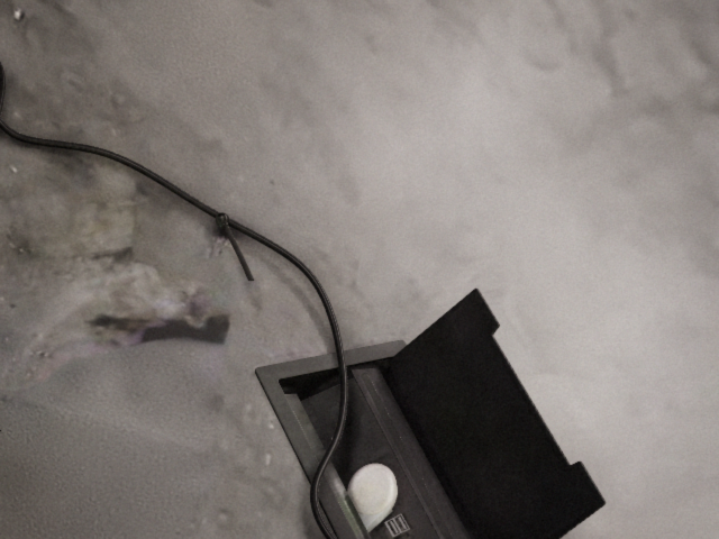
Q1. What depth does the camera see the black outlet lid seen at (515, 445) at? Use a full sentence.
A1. Relative to the camera, the black outlet lid seen at (515, 445) sits at a depth of 1.28 m.

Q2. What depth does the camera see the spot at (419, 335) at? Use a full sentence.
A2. Relative to the camera, the spot at (419, 335) sits at a depth of 1.34 m.

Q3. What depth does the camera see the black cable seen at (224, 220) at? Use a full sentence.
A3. Relative to the camera, the black cable seen at (224, 220) sits at a depth of 1.37 m.

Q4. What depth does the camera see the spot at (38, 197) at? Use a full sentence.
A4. Relative to the camera, the spot at (38, 197) sits at a depth of 1.34 m.

